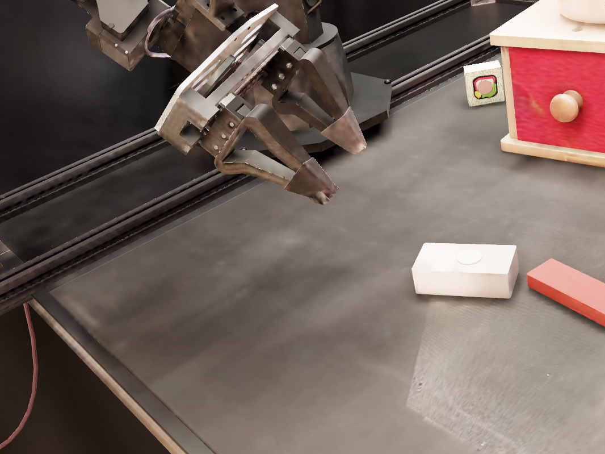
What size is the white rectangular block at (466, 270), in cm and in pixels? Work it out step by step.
True size ~ 7.5 cm
Edge pixels: (411, 269), (518, 272)
Apparent size = sqrt((518 - 411)**2 + (272 - 269)**2) = 107 px
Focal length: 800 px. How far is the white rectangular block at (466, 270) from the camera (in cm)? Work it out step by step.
Depth = focal length * true size / apparent size = 800 * 7.5 / 107 = 56.1 cm
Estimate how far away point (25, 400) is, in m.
0.937
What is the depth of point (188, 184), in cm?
75.9
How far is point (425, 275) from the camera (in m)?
0.561
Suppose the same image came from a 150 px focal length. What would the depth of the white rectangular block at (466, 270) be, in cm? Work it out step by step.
Depth = focal length * true size / apparent size = 150 * 7.5 / 107 = 10.5 cm
